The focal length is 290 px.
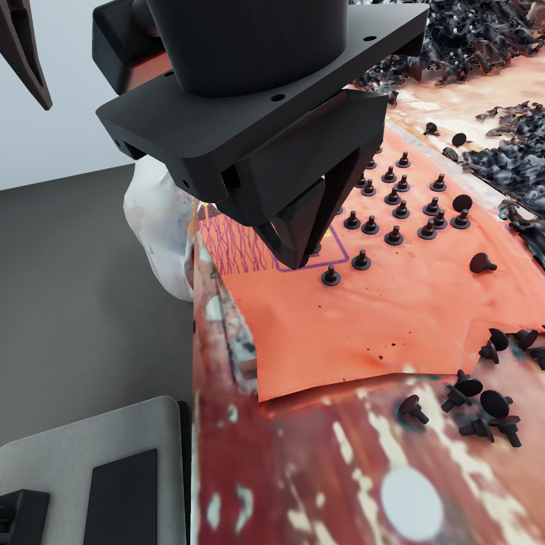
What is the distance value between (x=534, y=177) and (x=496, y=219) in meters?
0.066

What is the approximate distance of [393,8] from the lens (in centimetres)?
10.4

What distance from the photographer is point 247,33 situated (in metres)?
0.072

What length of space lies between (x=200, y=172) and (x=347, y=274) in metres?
0.162

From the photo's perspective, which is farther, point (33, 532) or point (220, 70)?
point (33, 532)

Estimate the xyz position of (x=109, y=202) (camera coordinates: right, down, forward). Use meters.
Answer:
(-1.027, -0.431, 1.819)

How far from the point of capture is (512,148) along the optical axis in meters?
0.308

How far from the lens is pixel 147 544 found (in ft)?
1.793

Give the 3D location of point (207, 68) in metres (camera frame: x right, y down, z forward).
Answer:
(-0.018, -0.054, 0.080)

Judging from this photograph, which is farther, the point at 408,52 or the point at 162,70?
the point at 162,70

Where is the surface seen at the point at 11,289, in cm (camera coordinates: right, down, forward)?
(-127.4, 8.3, 139.3)

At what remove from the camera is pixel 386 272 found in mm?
209

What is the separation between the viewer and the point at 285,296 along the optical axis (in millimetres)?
206

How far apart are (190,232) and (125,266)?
793 millimetres

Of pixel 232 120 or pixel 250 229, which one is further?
pixel 250 229

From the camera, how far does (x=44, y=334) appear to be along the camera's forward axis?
117.7 centimetres

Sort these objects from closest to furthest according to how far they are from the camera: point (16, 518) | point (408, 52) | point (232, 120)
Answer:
point (232, 120)
point (408, 52)
point (16, 518)

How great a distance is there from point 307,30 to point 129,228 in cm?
173.6

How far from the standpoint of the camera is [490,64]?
46.9 centimetres

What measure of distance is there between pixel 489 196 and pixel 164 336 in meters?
1.083

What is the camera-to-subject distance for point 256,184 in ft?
0.260

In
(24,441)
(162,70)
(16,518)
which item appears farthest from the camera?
(24,441)

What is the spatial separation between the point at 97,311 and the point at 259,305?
4.177 feet
